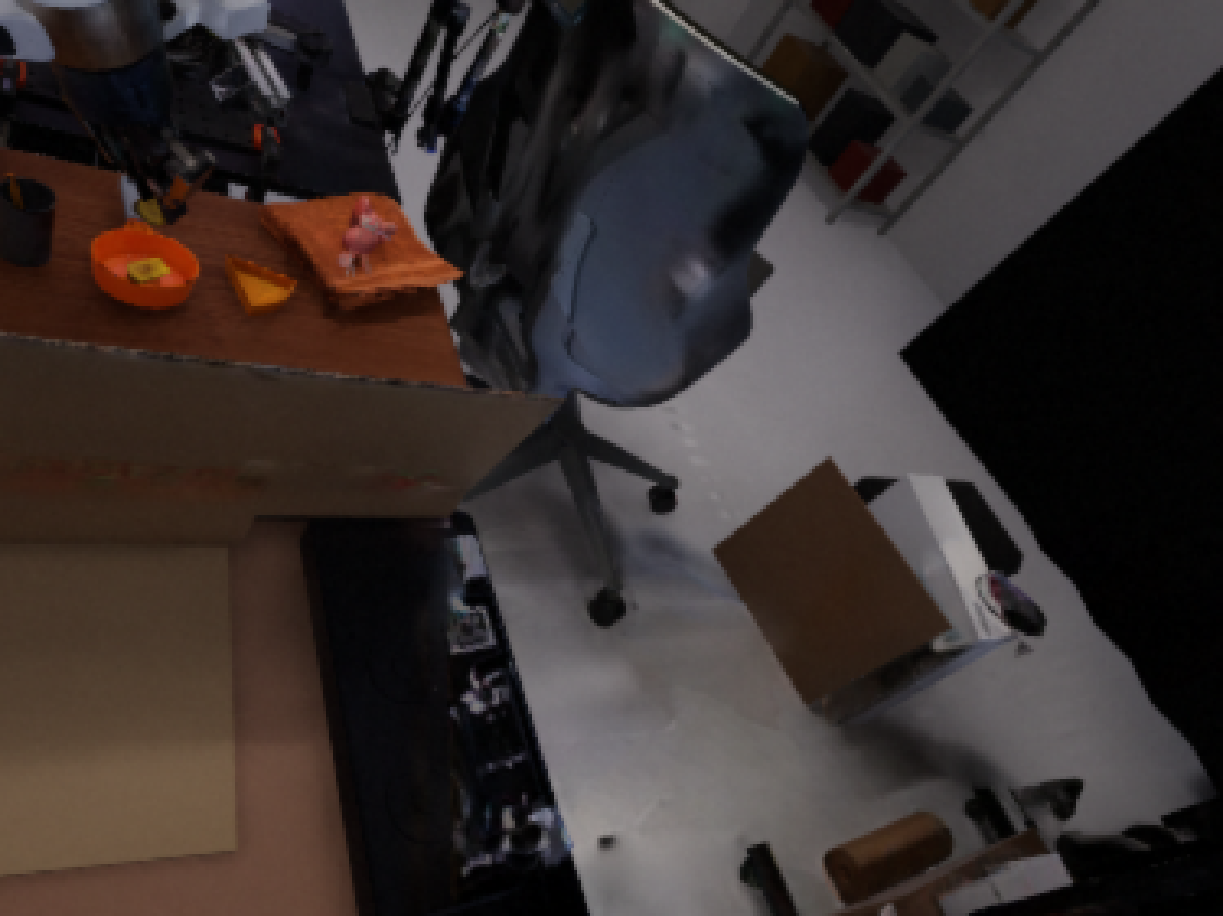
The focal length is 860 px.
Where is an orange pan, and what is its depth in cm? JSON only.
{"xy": [115, 252], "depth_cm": 79.4}
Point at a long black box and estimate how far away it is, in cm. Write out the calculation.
Pixel: (412, 741)
Edge pixels: (330, 746), (531, 714)
Span in pixels = √((531 - 330)² + (746 - 714)²) = 204 px
True span ≈ 18.1 cm
Depth = focal length · true span / span in pixels = 860 · 18.1 / 204 = 76.3 cm
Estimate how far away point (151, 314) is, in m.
0.78
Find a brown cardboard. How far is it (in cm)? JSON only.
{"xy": [83, 490], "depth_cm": 68.7}
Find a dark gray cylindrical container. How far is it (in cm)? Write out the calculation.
Pixel: (27, 226)
Edge pixels: (26, 180), (26, 266)
Span in pixels = 266 - 180 = 86 px
True span ≈ 7.2 cm
Depth = focal length · true span / span in pixels = 860 · 7.2 / 86 = 72.0 cm
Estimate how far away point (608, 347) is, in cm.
138.5
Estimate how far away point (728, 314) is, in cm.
131.6
